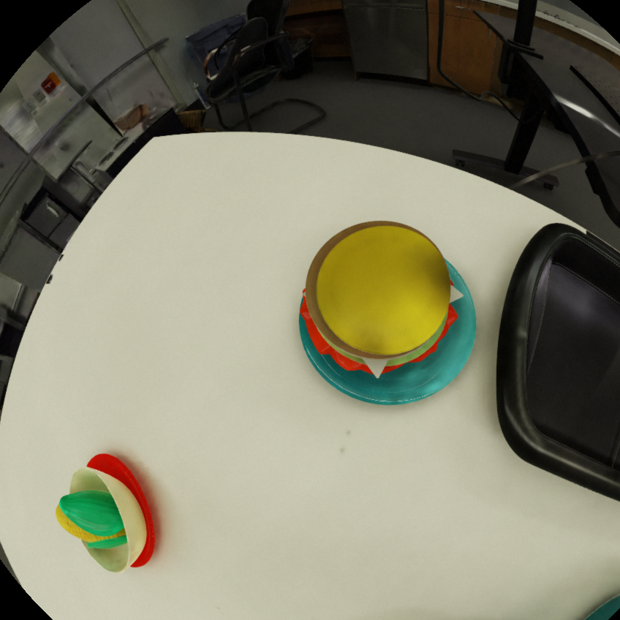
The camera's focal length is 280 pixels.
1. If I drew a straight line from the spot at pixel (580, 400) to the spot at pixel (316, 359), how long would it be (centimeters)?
About 16.8 cm.
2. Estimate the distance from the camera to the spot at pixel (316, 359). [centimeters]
About 14.9 cm.
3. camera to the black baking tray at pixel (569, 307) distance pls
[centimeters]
About 12.7 cm.
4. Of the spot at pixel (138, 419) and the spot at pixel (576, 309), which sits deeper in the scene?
The spot at pixel (138, 419).
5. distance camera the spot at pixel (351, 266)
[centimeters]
About 11.8 cm.
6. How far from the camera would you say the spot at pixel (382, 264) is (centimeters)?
About 11.3 cm.
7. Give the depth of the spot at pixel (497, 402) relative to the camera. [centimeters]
About 10.2 cm.
